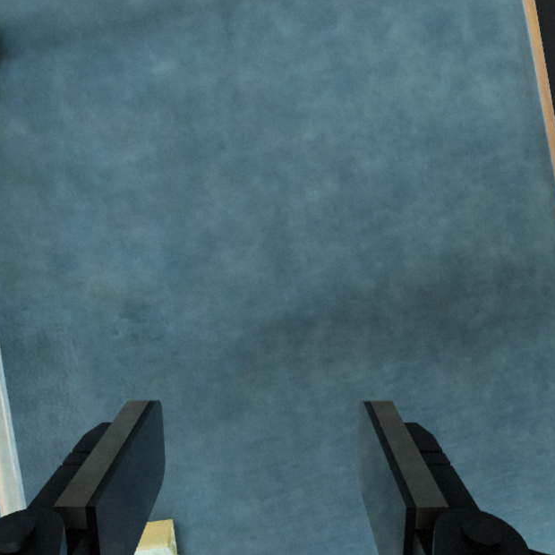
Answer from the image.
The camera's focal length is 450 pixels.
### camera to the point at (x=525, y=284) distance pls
20.7 centimetres

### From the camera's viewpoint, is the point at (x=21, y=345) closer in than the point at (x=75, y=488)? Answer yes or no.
No

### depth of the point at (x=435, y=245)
20.4 centimetres

